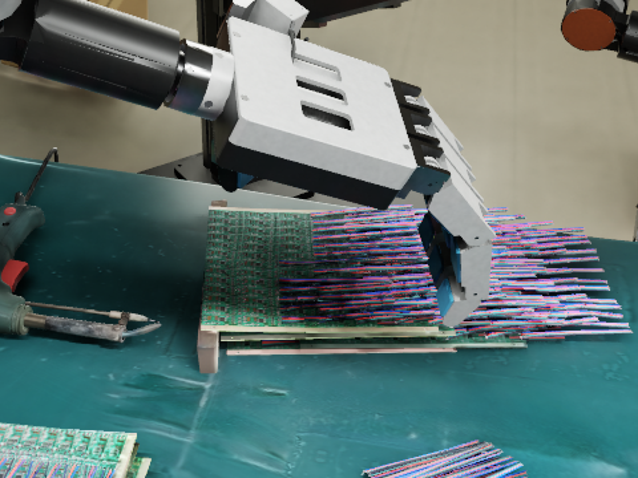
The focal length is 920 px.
From the viewpoint of this photo, the green circuit board panel at (287,234) is 853 mm away.
From the viewpoint of this photo, point (447,464) is 666 mm away.
From the viewpoint of this photo, point (109,21) is 495 mm away.
